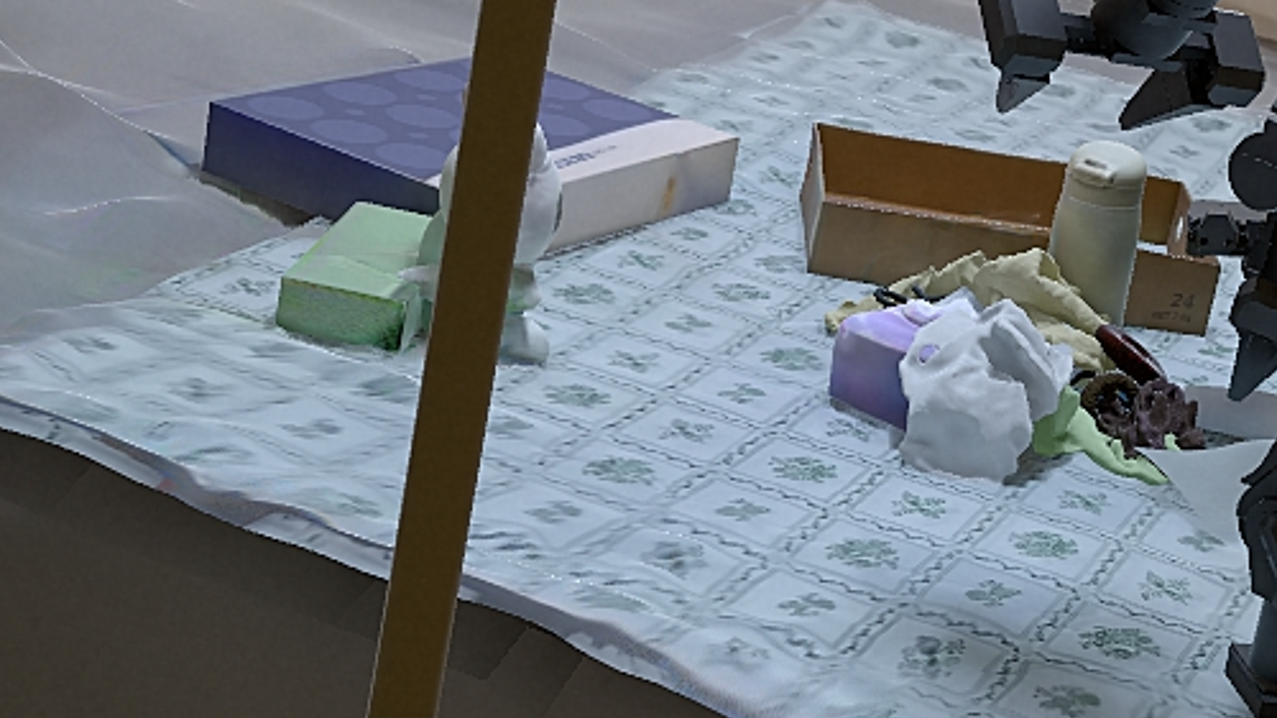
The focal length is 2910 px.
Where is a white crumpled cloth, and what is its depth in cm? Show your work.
Position in the image: (956, 387)
Edges: (919, 470), (1023, 314)
Apparent span = sqrt((1023 - 919)^2 + (470 - 314)^2) = 187 px
Physical span: about 13.5 cm
Distance from the camera = focal length * physical span / apparent span = 2910 * 13.5 / 187 = 210.1 cm
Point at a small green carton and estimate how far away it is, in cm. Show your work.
Position in the image: (317, 302)
Edges: (296, 260), (421, 287)
Apparent span = sqrt((421 - 296)^2 + (287 - 260)^2) = 128 px
Physical span: about 8.9 cm
Distance from the camera = focal length * physical span / apparent span = 2910 * 8.9 / 128 = 202.3 cm
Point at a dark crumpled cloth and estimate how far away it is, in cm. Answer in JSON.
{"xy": [1163, 404], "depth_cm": 210.5}
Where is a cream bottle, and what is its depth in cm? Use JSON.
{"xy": [1094, 251], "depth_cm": 221.7}
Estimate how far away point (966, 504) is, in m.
1.965
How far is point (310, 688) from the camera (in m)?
1.684
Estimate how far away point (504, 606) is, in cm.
164.5
